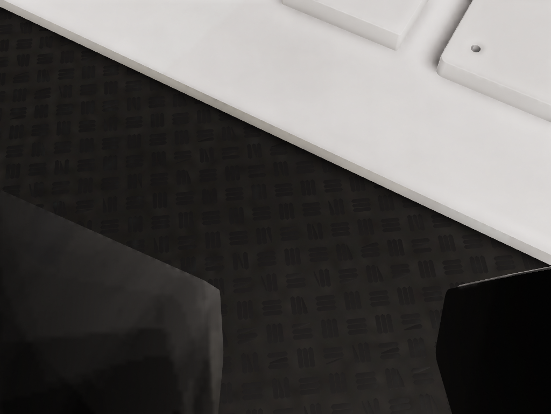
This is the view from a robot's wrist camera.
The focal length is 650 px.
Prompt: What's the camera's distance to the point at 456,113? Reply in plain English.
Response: The point at 456,113 has a depth from the camera of 0.226 m.

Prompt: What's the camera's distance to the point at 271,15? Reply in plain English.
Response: The point at 271,15 has a depth from the camera of 0.248 m.

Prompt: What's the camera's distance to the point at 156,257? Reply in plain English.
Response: The point at 156,257 has a depth from the camera of 0.210 m.

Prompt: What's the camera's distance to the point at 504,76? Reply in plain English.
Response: The point at 504,76 has a depth from the camera of 0.223 m.

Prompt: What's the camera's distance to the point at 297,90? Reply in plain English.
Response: The point at 297,90 has a depth from the camera of 0.231 m.

